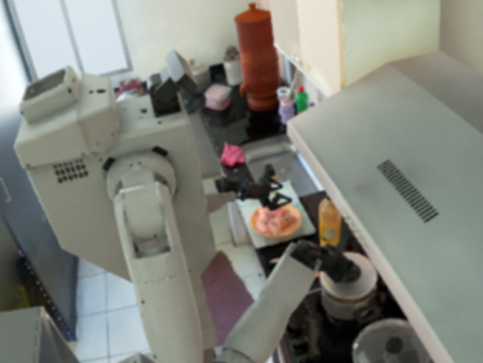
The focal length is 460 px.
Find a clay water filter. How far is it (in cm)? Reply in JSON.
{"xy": [262, 61], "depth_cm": 240.8}
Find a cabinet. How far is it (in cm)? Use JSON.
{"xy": [315, 35], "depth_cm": 121.8}
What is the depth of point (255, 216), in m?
1.77
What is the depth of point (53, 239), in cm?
251.7
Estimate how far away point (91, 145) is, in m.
0.93
